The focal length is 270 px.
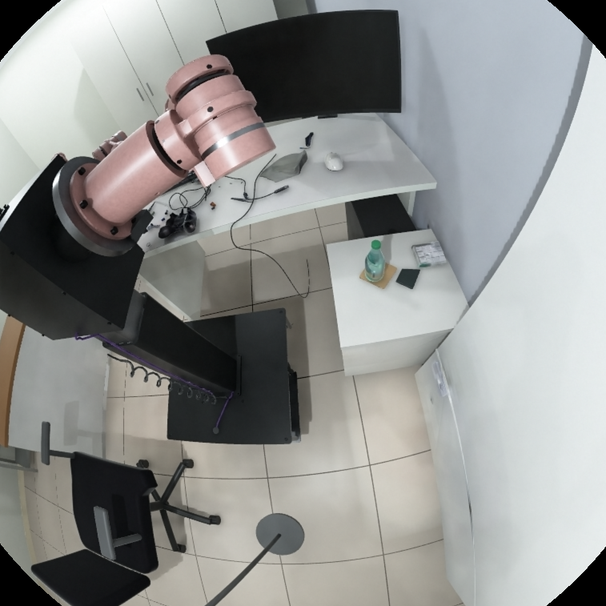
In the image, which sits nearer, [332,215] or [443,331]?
[443,331]

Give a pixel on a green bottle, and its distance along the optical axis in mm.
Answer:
(375, 274), 816 mm

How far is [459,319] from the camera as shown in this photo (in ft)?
2.462

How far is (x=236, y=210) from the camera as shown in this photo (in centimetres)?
85.5

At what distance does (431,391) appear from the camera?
97.1 cm

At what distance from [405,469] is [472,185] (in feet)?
3.855

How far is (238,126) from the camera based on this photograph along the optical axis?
235 mm

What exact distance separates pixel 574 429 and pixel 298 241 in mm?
1702

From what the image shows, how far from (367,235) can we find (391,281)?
10.63 inches

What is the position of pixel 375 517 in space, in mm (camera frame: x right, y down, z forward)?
(335, 991, 925)

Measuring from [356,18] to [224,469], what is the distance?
6.247ft

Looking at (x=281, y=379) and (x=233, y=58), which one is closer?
(x=233, y=58)

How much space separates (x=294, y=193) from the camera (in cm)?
83.8

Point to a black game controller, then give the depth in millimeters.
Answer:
(186,218), 826 millimeters

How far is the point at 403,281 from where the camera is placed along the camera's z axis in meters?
0.844

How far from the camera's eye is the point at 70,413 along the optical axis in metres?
1.111

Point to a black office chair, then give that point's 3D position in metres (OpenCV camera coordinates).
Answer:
(123, 520), at (-0.701, 0.850, 0.626)

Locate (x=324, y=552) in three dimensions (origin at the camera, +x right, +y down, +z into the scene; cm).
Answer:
(10.1, 118.3, 87.2)

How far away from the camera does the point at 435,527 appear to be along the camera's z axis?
32.69 inches

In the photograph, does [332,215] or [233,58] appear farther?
[332,215]

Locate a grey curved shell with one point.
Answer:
[288, 165]
